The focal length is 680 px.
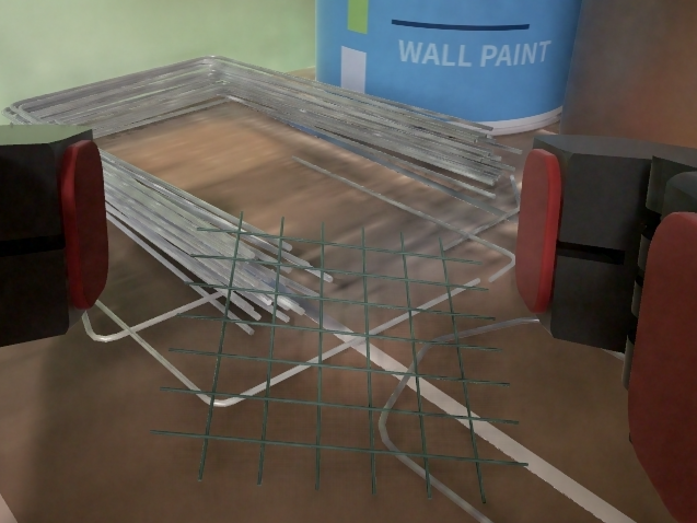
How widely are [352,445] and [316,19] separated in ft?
0.845

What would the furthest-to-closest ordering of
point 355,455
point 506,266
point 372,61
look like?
point 372,61 → point 506,266 → point 355,455

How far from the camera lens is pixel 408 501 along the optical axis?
0.144 metres

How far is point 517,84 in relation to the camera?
315 mm

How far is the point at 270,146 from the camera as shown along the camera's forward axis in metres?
0.309

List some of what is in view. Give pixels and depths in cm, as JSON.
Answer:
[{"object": "dark green wire mesh square", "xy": [176, 390], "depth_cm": 14.8}]

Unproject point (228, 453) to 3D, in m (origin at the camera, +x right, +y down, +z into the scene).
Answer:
(-0.027, 0.043, 0.154)

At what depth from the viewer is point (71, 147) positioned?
0.137m

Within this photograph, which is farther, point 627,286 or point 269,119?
point 269,119

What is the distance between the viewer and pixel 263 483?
0.484ft

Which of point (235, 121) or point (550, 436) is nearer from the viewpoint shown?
point (550, 436)

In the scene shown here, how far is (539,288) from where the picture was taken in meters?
0.140

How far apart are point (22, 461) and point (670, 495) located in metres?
0.132

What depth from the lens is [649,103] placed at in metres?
0.248

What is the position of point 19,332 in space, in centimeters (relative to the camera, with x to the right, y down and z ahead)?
(-6.3, 1.4, 13.1)

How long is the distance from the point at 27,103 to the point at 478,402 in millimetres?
225

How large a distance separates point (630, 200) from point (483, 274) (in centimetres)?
9.6

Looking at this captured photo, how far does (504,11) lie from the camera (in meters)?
0.295
